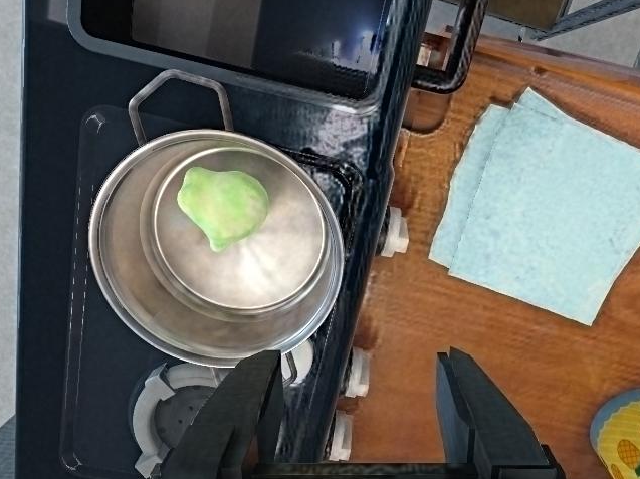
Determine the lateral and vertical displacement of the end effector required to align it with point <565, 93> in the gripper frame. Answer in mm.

right: 113 millimetres, then up: 97 millimetres

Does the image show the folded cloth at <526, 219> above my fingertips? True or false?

true

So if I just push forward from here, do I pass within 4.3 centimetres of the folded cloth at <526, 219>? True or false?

false

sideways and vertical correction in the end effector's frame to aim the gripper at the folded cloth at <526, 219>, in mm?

right: 97 millimetres, then up: 25 millimetres

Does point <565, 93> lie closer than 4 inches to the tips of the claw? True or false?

false

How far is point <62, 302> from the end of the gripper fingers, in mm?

168 millimetres

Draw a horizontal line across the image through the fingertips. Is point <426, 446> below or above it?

below

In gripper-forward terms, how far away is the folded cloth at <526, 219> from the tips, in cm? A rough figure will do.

11 centimetres

